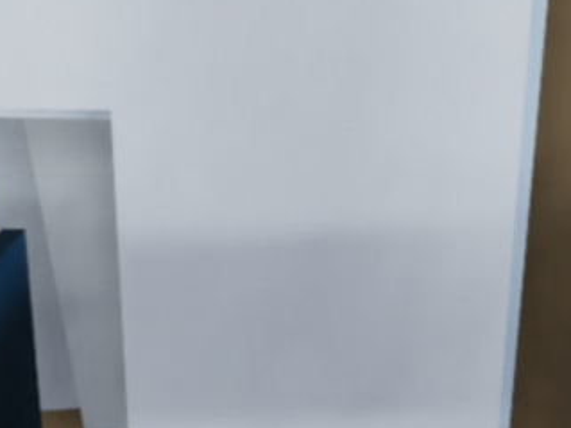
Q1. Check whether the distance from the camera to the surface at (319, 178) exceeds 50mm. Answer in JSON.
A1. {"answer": true}

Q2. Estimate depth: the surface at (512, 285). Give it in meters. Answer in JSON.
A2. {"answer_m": 0.105}

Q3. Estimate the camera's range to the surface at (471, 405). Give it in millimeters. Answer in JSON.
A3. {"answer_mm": 107}

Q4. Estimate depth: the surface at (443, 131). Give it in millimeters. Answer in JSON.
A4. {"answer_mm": 99}

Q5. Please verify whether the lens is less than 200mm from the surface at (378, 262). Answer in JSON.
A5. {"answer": true}

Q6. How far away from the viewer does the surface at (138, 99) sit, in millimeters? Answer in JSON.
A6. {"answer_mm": 99}

